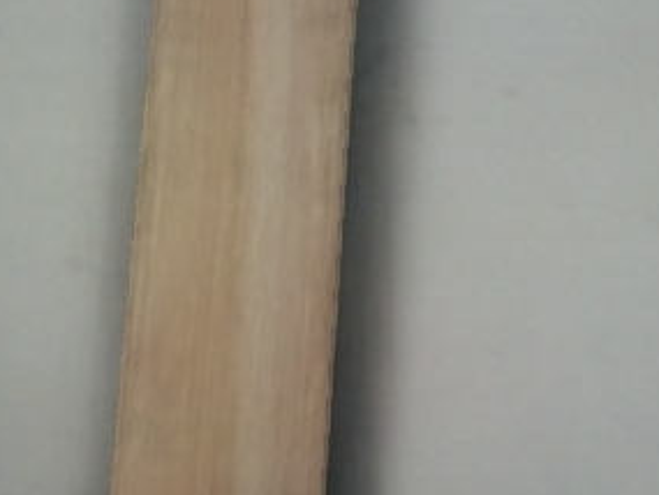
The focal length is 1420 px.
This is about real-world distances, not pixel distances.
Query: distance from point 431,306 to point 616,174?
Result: 2.1 centimetres
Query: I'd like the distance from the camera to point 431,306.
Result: 12.8 centimetres
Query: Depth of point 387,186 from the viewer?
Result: 12.9 centimetres
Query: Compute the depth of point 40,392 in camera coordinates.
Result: 12.4 centimetres
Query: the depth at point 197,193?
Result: 11.8 centimetres
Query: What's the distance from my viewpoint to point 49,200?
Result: 12.7 centimetres
